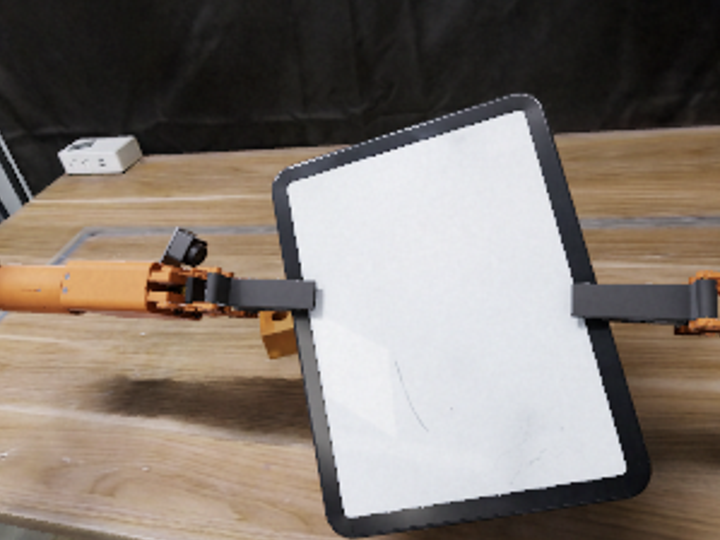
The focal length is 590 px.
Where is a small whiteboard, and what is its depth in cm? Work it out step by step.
Position in the image: (487, 408)
Opposite edges: (383, 135), (497, 518)
Size in pixels = sqrt((497 - 383)**2 + (518 - 135)**2) = 400 px
Actual size ~ 28.0 cm
Distance from the camera = focal length * actual size / size in pixels = 590 * 28.0 / 400 = 41.3 cm
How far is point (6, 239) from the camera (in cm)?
100.9
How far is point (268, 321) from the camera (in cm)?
64.3
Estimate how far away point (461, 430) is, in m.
0.399
